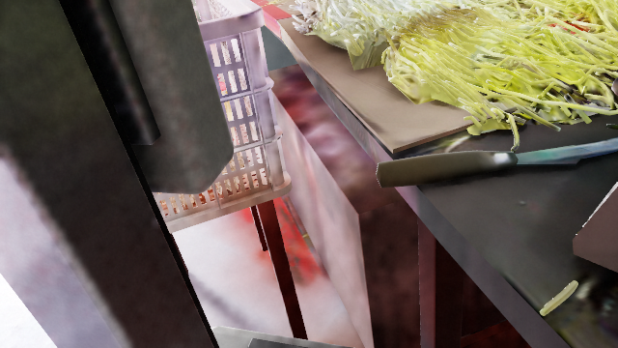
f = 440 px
1. Which is at a greater distance from the camera, the dark red bar at pixel (268, 238) or the dark knife at pixel (450, 167)?
The dark red bar.
2. which is nearer, pixel (603, 29) or pixel (25, 45)
Pixel (25, 45).
3. Tell me the distance from the viewpoint to pixel (60, 62).
12.8 inches.
4. Find the distance between pixel (446, 192) and the camera.
12.4 inches.
5. Depth reading at pixel (373, 277)?
36.2 inches.
6. As seen in the photo, which lies farther from the camera: pixel (55, 181) or pixel (353, 125)?
Pixel (353, 125).
7. What distance is there between the dark knife at pixel (450, 167) and pixel (25, 45)?
12.0 inches.
